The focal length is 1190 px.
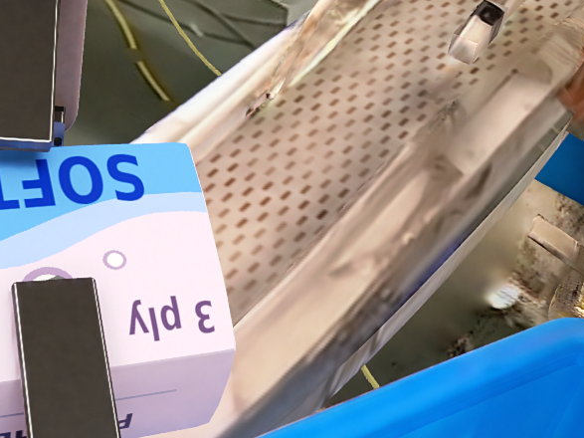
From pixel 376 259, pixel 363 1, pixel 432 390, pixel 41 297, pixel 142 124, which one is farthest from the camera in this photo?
pixel 142 124

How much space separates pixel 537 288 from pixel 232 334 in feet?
5.161

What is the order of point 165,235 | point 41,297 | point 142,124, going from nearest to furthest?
point 41,297 < point 165,235 < point 142,124

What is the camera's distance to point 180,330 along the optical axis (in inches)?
14.68

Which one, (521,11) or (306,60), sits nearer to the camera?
(306,60)

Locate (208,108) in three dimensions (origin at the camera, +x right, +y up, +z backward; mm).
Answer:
(-55, 73, -782)

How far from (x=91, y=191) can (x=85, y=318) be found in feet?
0.178

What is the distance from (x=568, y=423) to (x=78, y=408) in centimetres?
33.9

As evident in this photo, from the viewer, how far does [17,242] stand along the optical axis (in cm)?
37.9

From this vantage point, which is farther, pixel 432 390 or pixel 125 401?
pixel 432 390

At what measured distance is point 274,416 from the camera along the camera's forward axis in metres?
0.635

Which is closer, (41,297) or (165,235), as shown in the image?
(41,297)

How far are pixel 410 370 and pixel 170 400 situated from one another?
1362 mm

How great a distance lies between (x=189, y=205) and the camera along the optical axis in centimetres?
40.4

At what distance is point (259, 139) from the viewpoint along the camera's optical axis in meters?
0.783

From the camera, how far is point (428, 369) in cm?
56.3

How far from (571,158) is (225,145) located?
1.358 m

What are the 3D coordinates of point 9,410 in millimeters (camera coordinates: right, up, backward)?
(-87, -59, -363)

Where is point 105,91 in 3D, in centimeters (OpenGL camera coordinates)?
(-33.1, 22.7, -210.4)

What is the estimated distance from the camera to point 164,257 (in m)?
0.388

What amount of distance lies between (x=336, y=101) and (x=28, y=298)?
0.487 m

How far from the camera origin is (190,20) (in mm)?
2307

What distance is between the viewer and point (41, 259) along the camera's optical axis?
14.86 inches
